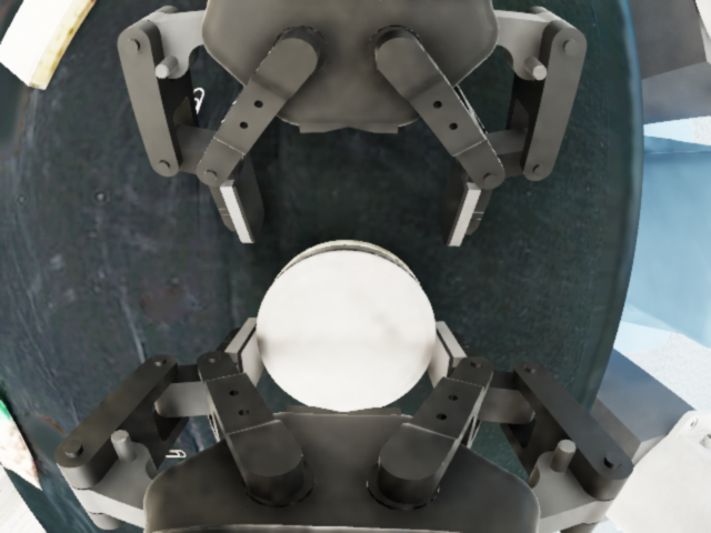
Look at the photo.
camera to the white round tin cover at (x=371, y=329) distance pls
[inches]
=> about 5.1in
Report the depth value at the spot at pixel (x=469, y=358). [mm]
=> about 110mm
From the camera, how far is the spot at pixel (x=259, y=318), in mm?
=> about 130mm
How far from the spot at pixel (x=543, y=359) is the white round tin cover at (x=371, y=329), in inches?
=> about 5.3in
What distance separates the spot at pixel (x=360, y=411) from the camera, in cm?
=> about 8.5cm
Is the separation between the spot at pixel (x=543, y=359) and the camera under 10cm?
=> no
